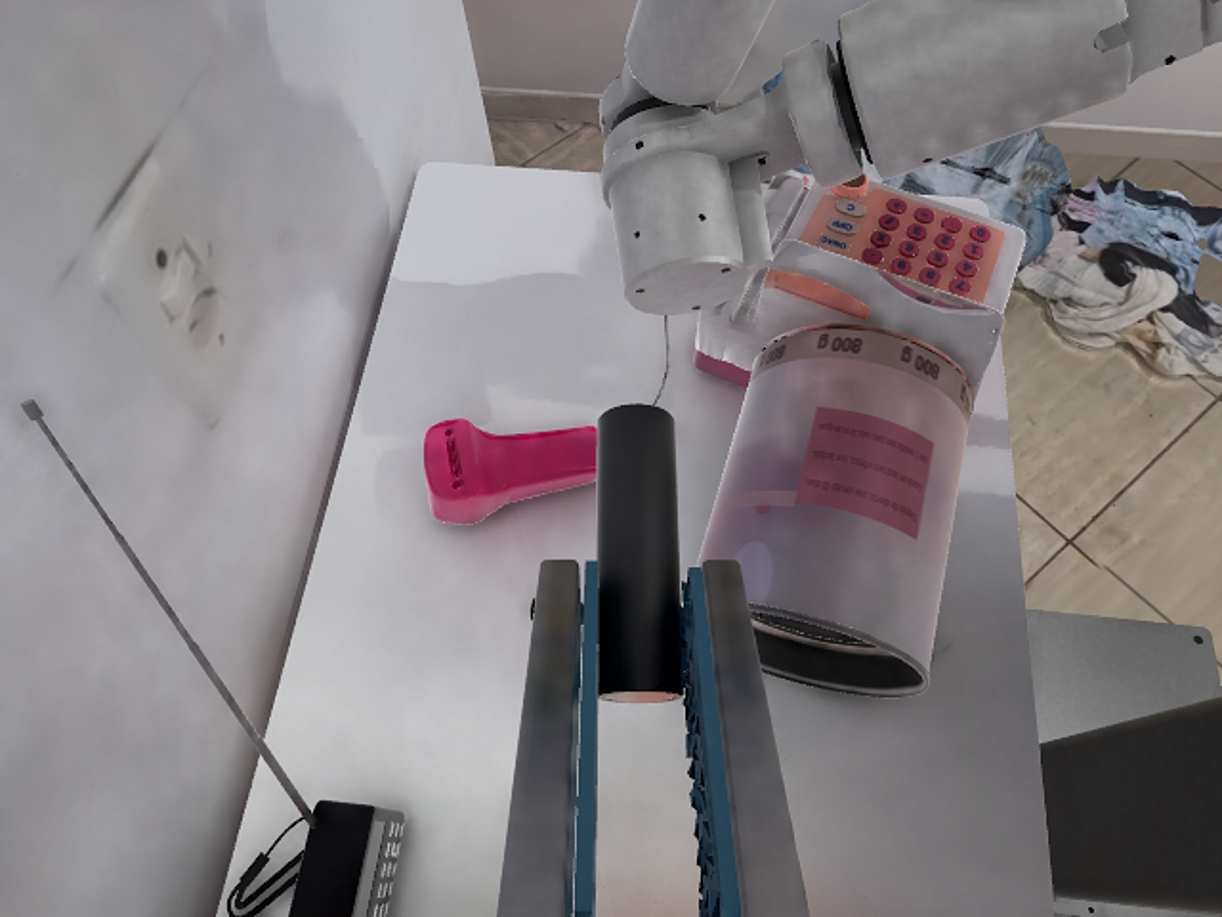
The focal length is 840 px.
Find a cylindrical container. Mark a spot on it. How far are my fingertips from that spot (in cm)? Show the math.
Where the fingertips would meet: at (639, 603), depth ≈ 13.7 cm
Cylindrical container: at (823, 579), depth ≈ 39.0 cm
Forward = object depth - fingertip depth = 39.0 - 13.7 = 25.3 cm
Right of the fingertips ≈ 9.4 cm
Down from the fingertips ≈ 3.3 cm
Straight-line distance = √(forward² + right² + down²) = √(25.3² + 9.4² + 3.3²) = 27.2 cm
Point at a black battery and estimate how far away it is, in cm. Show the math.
Pixel: (652, 595)
Opposite edges: (636, 403), (640, 702)
Size in pixels = √((640 - 636)² + (702 - 403)²) = 299 px
Real size ≈ 5.0 cm
Distance = focal length · real size / size in pixels = 840 · 5.0 / 299 = 14.0 cm
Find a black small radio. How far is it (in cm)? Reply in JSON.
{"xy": [367, 835], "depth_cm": 40.5}
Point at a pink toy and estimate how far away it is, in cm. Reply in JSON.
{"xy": [482, 467], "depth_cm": 51.6}
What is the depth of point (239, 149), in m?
0.42
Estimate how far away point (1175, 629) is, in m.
1.15
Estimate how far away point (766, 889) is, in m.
0.09
